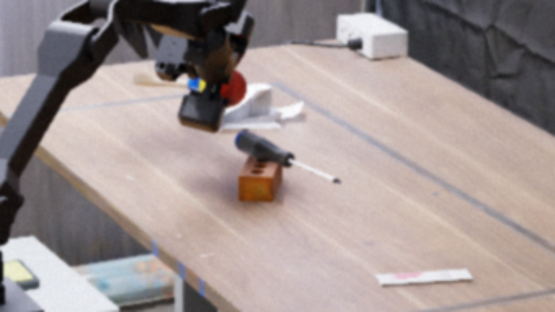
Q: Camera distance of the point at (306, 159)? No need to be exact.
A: 4.1 m
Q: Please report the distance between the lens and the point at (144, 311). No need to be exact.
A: 5.9 m
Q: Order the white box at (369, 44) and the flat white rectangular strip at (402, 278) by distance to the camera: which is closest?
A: the flat white rectangular strip
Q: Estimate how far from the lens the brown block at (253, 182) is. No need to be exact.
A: 3.9 m
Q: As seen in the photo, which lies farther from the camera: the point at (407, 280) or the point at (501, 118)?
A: the point at (501, 118)
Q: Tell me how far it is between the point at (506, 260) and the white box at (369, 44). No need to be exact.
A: 1.0 m
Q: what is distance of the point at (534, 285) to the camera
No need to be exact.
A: 3.6 m
